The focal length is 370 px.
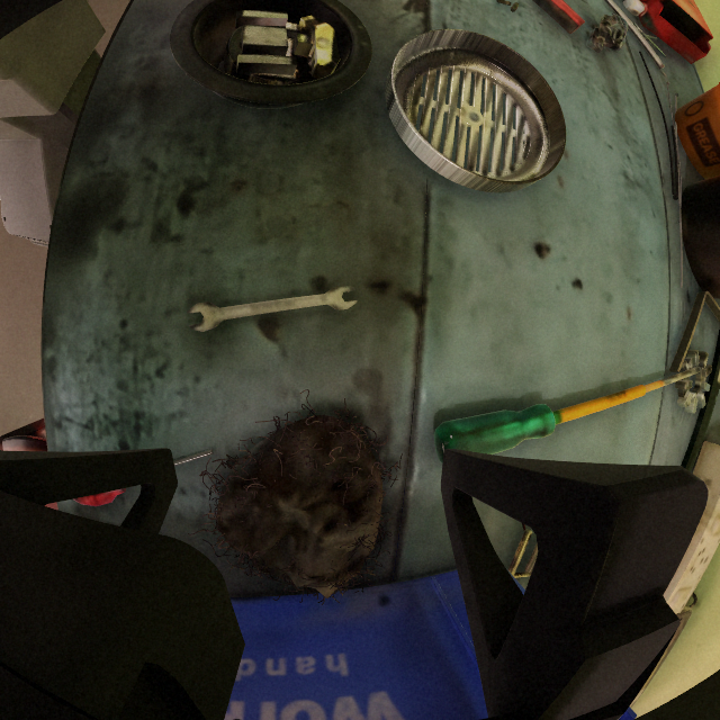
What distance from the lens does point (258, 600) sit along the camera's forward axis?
0.654 ft

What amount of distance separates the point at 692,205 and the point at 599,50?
0.165 meters

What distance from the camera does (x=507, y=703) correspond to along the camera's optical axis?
46mm

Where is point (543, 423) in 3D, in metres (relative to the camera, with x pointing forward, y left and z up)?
(0.196, -0.107, -0.037)

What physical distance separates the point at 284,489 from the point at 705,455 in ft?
1.299

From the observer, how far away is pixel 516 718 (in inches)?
1.54

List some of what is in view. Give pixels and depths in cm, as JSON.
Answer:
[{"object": "open end spanner", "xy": [331, 299], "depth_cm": 19.1}, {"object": "round metal grille", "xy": [480, 62], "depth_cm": 18.6}, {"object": "long thin rod", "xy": [659, 64], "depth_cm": 21.3}]

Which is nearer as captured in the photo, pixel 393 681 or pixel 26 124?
pixel 393 681

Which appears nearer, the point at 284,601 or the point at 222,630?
the point at 222,630

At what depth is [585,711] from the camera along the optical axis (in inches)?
1.39

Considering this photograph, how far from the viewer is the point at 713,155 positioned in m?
0.200

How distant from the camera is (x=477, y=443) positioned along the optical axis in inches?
7.42

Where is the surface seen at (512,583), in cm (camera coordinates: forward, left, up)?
(7.3, -3.7, -5.4)

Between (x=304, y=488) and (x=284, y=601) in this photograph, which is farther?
(x=284, y=601)

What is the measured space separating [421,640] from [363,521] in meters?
0.077

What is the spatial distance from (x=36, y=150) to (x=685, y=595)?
4.126 ft

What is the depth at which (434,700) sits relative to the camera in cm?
11.6

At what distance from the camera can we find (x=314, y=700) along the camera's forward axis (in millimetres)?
120
